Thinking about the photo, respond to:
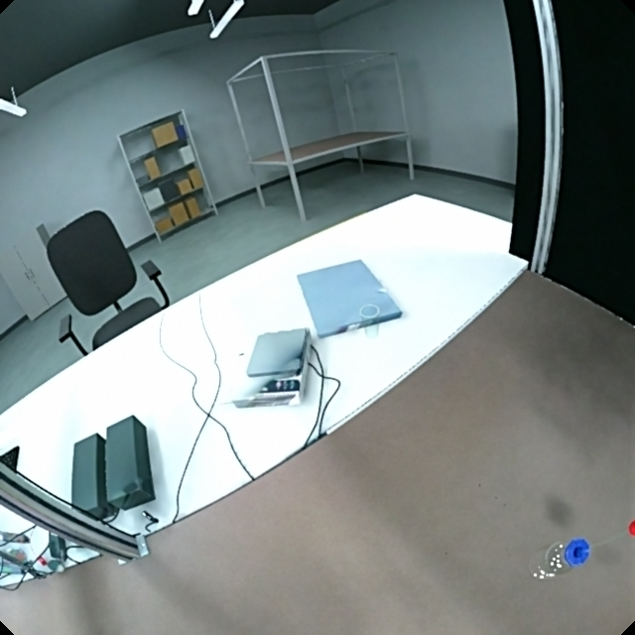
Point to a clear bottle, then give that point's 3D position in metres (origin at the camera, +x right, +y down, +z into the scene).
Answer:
(547, 566), at (0.292, 0.316, 0.210)

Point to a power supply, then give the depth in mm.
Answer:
[132, 460], 474 mm

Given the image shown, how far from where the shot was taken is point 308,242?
116.6 cm

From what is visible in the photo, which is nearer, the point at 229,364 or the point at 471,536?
the point at 471,536

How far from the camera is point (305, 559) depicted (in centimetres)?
35.3

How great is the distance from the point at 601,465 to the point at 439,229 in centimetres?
94.9

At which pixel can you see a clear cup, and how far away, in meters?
(373, 323), 0.658 meters

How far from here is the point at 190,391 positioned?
2.210 feet

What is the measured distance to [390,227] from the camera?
113.6 cm

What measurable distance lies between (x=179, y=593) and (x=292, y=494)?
10.89 inches

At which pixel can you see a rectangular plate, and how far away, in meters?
[286,343], 0.667 meters

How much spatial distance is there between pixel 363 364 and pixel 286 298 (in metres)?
0.356

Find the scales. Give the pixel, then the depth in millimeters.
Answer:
[277, 390], 587 millimeters

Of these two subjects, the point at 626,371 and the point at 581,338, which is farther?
the point at 581,338

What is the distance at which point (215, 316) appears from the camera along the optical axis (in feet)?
2.951

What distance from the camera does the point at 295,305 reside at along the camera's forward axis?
2.813 ft

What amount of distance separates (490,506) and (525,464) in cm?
9.7

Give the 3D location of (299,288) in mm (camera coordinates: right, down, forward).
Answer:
(-56, -89, 921)

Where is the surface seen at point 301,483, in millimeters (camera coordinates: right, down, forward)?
(-28, 280, 457)

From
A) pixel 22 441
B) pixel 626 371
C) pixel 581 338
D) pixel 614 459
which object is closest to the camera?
pixel 614 459

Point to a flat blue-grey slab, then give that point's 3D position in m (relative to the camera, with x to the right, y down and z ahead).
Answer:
(331, 303), at (0.038, -0.038, 0.803)

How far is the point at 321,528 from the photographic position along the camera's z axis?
39.0 cm

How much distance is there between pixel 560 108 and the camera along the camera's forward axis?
43.7 cm
